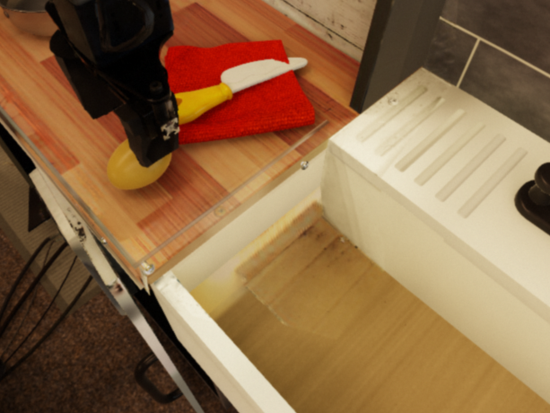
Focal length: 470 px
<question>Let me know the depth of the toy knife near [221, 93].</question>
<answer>13.5in</answer>
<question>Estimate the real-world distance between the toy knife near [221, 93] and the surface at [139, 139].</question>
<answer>4.7in</answer>
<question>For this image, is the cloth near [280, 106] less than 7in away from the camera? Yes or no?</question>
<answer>no</answer>
